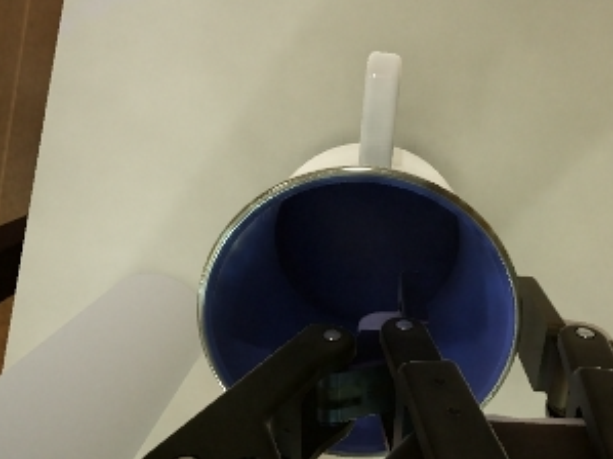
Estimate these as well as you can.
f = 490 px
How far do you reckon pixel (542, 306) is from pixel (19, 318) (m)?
0.250 metres
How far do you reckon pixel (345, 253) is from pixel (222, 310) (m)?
0.082 metres
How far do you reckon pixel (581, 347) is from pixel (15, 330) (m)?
0.266 metres
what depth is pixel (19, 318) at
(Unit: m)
0.267 metres
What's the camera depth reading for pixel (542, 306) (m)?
0.133 metres
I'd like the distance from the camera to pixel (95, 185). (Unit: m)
0.239 metres
